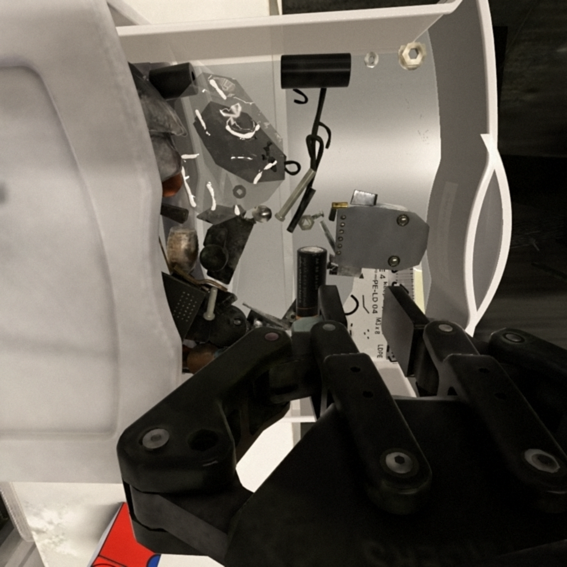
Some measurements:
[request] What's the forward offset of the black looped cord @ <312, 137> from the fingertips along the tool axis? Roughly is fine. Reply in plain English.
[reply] 2 centimeters in the pointing direction.
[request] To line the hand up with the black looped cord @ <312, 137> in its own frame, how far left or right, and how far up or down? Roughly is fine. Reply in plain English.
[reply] Aligning the claw with the black looped cord @ <312, 137> in the tool frame takes 2 centimeters to the left and 7 centimeters up.
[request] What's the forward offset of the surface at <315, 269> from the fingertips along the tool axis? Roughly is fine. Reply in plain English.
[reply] 1 centimeter in the pointing direction.
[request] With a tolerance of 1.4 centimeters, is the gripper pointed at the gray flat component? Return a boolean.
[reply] false
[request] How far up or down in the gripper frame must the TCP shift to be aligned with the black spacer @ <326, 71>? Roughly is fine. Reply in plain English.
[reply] You need 9 centimeters up.
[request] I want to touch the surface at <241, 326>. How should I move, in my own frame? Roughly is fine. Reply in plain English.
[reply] Estimate: 5 centimeters to the left, 2 centimeters down and 2 centimeters forward.
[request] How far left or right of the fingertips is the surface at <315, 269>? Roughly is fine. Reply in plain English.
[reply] For the surface at <315, 269>: 2 centimeters to the left.
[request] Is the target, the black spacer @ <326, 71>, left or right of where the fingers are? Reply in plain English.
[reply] Hmm, left.
